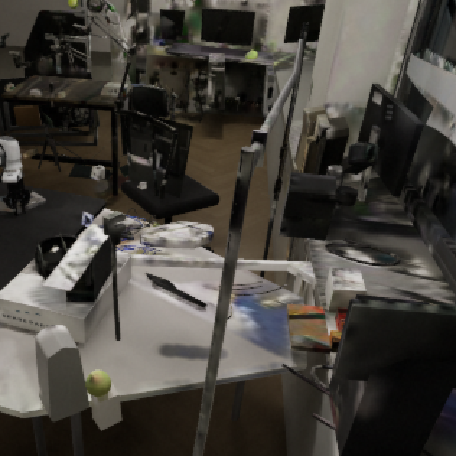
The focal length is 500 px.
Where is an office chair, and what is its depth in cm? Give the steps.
Position in the image: (146, 145)
Edges: (131, 91), (178, 214)
Apparent span = sqrt((178 - 131)^2 + (214 - 91)^2) = 132 px
True span: about 76.1 cm
Depth = focal length * true span / apparent span = 500 * 76.1 / 132 = 288.3 cm
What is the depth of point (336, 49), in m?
2.75
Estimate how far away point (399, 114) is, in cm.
216.5
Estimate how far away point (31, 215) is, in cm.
230.9
